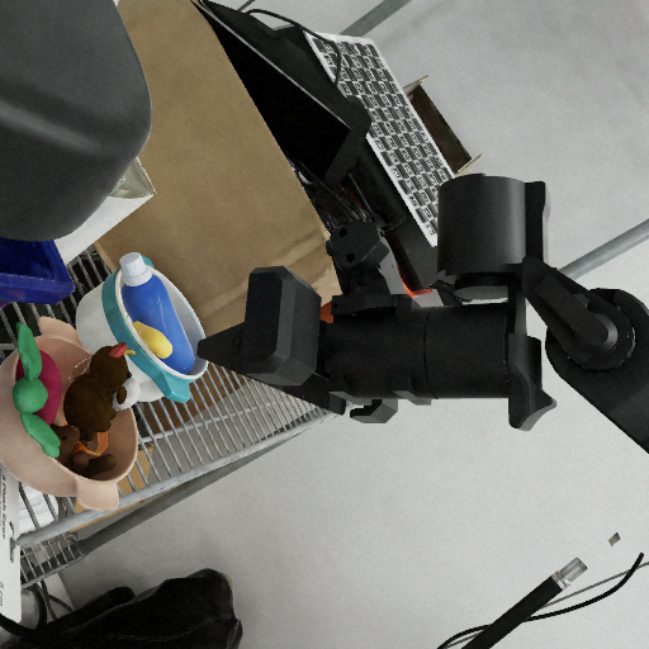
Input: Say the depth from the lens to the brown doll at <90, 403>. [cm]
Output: Close to 53.8 cm.
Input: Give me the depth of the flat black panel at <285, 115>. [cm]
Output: Its depth is about 77.8 cm.
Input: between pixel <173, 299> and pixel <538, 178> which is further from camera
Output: I think pixel <538, 178>.
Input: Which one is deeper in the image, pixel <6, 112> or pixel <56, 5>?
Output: The more distant is pixel <56, 5>.
